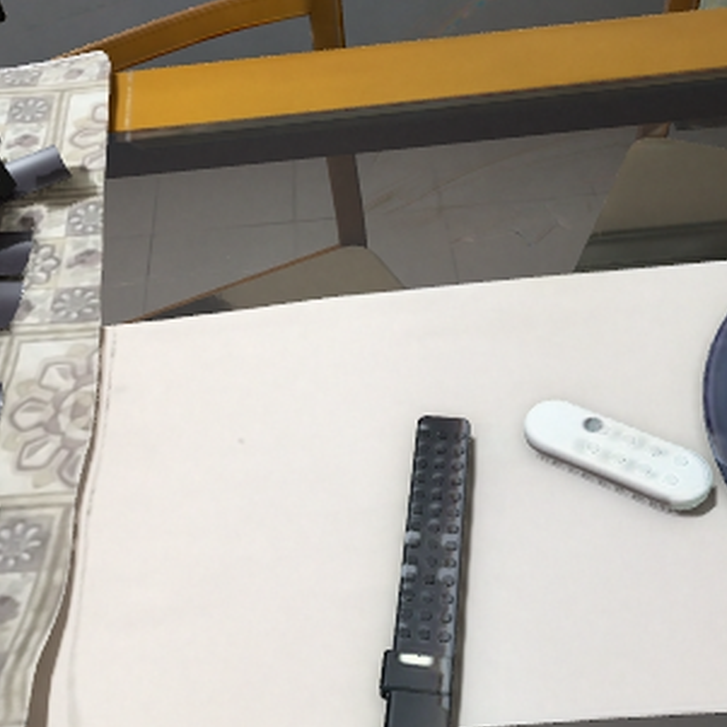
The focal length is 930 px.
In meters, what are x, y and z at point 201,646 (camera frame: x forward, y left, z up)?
(0.513, 0.092, -0.161)

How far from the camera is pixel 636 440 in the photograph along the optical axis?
0.579 m

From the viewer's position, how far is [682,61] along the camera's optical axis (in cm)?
87.5

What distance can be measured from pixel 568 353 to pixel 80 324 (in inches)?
13.71

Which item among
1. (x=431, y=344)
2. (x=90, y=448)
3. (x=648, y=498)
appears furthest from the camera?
(x=431, y=344)

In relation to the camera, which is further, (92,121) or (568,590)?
(92,121)

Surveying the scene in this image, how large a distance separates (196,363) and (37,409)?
115mm

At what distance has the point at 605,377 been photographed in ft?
2.080

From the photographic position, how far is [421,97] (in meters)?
0.862

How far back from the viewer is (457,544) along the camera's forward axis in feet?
1.752

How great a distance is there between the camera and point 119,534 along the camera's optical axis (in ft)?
1.854

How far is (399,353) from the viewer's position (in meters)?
0.657

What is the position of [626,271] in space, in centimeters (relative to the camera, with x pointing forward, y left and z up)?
(70.0, -18.9, 6.4)

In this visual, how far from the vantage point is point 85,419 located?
620 mm

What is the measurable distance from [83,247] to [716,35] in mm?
595

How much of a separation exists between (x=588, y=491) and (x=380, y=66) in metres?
0.494

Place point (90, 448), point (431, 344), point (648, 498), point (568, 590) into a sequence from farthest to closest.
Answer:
point (431, 344) → point (90, 448) → point (648, 498) → point (568, 590)

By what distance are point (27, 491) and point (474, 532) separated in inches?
11.21

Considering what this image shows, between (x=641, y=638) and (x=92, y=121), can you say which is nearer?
(x=641, y=638)

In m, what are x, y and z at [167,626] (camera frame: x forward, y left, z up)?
(0.522, 0.113, -0.152)

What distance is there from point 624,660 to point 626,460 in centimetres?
12.4

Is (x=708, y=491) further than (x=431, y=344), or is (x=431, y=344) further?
(x=431, y=344)

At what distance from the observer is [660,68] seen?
87.0 centimetres
